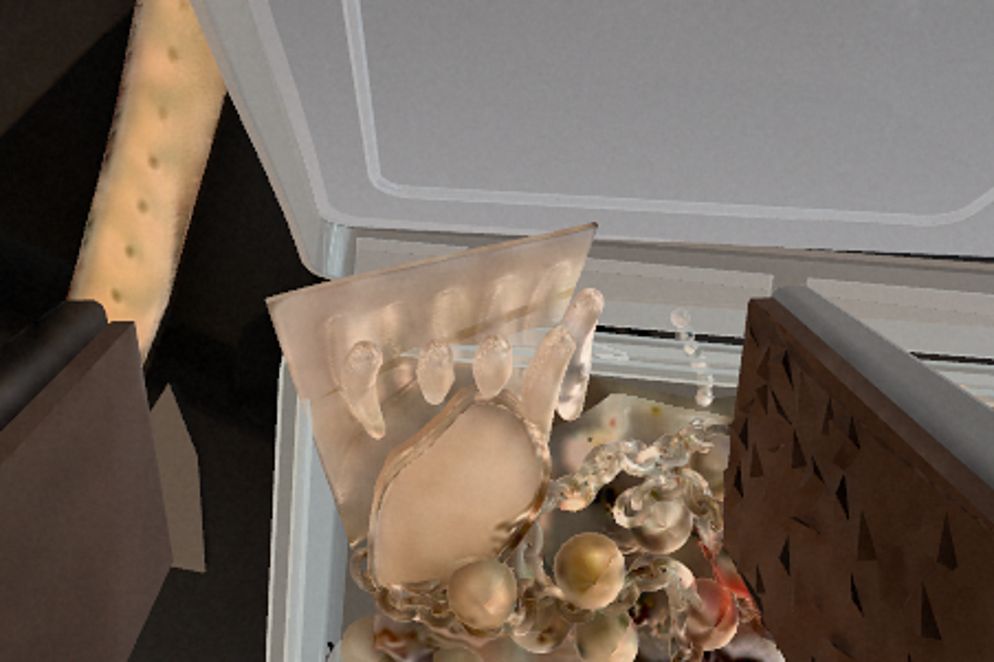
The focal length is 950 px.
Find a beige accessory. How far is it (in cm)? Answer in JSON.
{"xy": [390, 418], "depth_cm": 12.9}
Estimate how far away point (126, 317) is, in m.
0.16
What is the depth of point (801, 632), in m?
0.07
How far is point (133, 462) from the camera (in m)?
0.08
